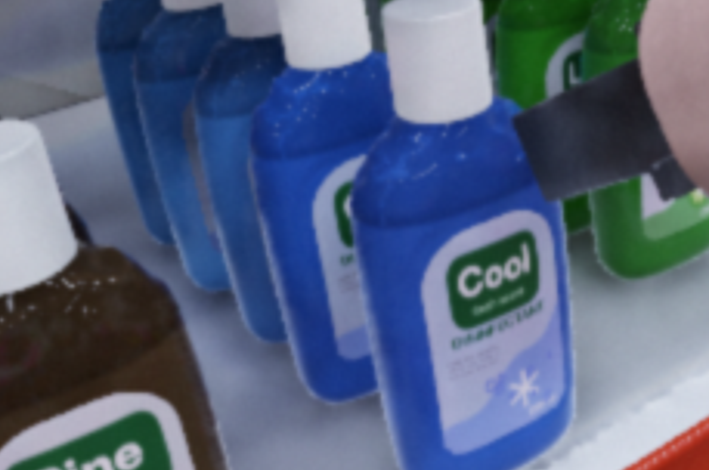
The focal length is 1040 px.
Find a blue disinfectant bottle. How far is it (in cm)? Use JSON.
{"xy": [434, 295], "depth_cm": 32.3}
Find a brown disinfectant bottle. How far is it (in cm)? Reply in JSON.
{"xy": [29, 449], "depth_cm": 25.4}
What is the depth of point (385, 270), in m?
0.318
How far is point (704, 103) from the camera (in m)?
0.169
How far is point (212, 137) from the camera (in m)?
0.416
